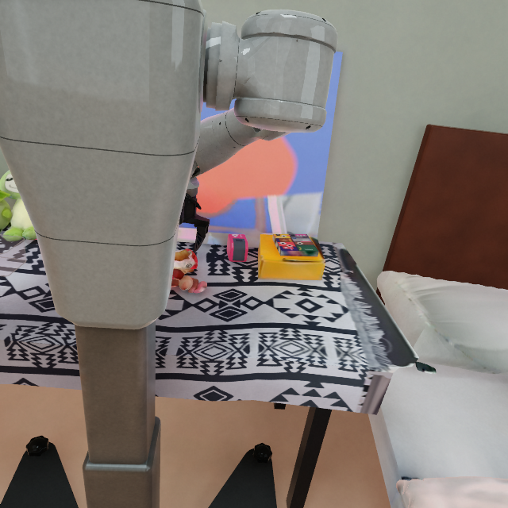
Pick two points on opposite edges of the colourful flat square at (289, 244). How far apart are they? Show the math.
Actual size: about 11.4 cm
Endpoints: (275, 244), (315, 245)
Size in pixels = sqrt((315 - 275)^2 + (245 - 244)^2) = 40 px
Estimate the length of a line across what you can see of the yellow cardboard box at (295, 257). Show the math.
Actual size: about 18.8 cm
Endpoints: (258, 257), (323, 257)
Size in pixels = 323 - 258 = 65 px
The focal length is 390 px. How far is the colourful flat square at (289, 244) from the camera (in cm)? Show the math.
Distance = focal length * actual size / size in pixels = 390 * 11.4 / 40 = 111.2 cm
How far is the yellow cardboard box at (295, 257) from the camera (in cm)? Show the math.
Distance = focal length * actual size / size in pixels = 390 * 18.8 / 65 = 112.8 cm
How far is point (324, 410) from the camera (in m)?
1.04
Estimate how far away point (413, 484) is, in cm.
88.2
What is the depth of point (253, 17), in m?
0.42
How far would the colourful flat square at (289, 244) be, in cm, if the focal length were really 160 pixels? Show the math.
Distance = focal length * actual size / size in pixels = 160 * 11.4 / 40 = 45.6 cm
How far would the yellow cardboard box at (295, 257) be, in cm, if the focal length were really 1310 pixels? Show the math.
Distance = focal length * actual size / size in pixels = 1310 * 18.8 / 65 = 378.9 cm
